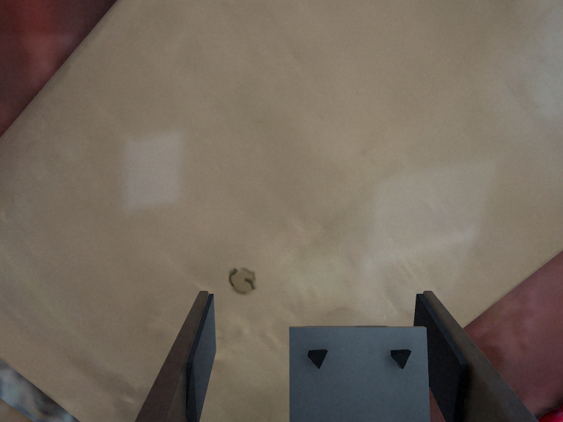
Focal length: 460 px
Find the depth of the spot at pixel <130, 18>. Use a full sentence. In this image, the depth of the spot at pixel <130, 18> is roughly 262 millimetres.
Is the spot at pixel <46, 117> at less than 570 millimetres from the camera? Yes
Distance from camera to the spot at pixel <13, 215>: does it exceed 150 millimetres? Yes
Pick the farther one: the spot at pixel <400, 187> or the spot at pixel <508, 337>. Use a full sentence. Of the spot at pixel <400, 187> and the spot at pixel <508, 337>, the camera is farther from the spot at pixel <508, 337>.
